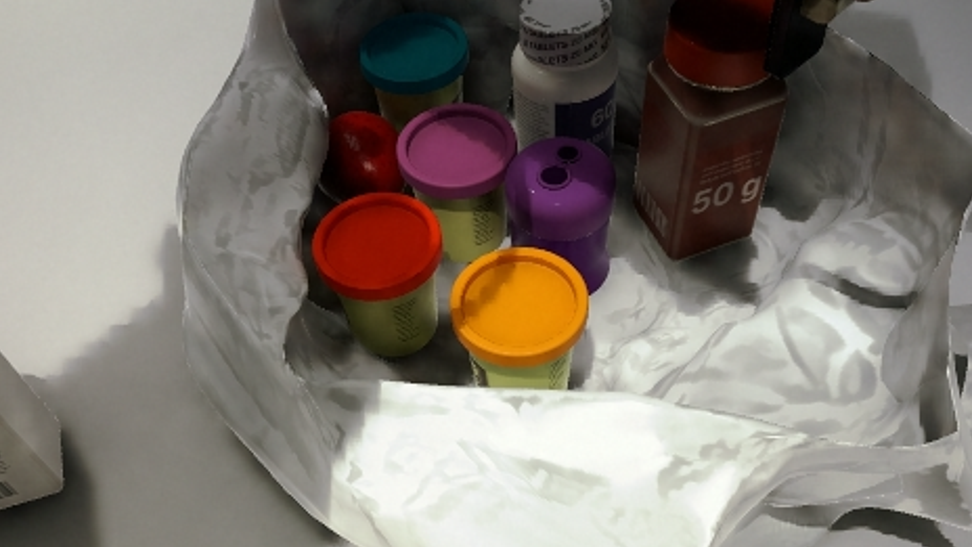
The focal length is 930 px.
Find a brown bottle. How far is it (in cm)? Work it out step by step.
Location: (704, 154)
Opposite edges: (639, 151), (766, 177)
Span in the image = √((766 - 639)² + (177 - 151)²) = 130 px
True span ≈ 5.4 cm
Distance = focal length · true span / span in the image = 930 · 5.4 / 130 = 38.6 cm
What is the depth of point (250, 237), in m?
0.358
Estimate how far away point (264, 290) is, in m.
0.347
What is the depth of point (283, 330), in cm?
32.7
